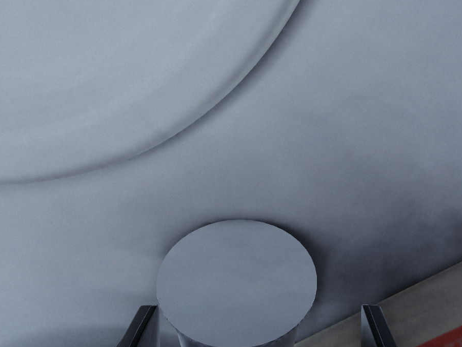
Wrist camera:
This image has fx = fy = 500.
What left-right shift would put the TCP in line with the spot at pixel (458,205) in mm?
right: 72
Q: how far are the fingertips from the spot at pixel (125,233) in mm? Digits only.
59
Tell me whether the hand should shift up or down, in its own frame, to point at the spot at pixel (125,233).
up
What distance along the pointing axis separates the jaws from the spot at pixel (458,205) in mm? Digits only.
11
